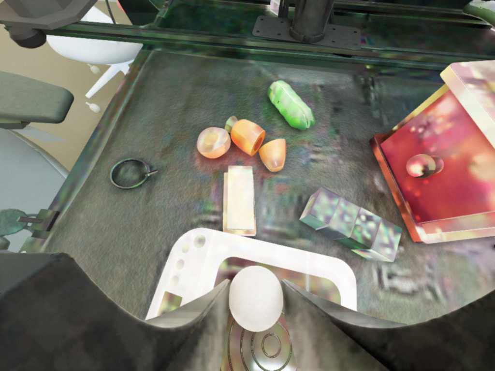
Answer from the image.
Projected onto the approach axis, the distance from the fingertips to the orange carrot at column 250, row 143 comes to 0.137m.
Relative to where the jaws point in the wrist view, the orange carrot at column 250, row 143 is 0.073m up.
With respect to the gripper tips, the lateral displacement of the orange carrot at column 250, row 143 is 0.001m left.
